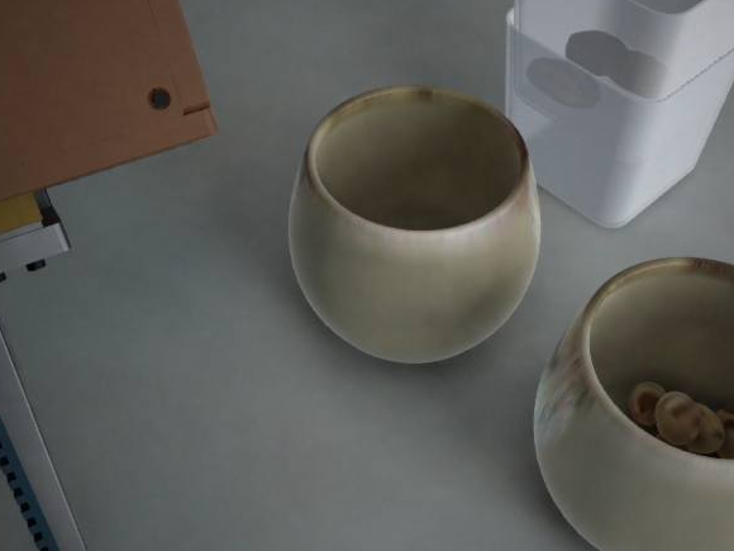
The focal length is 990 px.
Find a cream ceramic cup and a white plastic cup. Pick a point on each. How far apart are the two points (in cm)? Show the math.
Cream ceramic cup: pixel (439, 185), depth ≈ 33.8 cm
White plastic cup: pixel (592, 161), depth ≈ 33.3 cm
Gap in the image plane ≈ 5.2 cm
Depth gap = 33.8 - 33.3 = 0.5 cm
Total distance = sqrt(gap in the image plane^2 + depth gap^2) = sqrt(5.2^2 + 0.5^2) = 5.2 cm
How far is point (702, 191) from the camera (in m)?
0.37
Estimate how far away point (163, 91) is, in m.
0.20
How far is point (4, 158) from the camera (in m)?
0.19
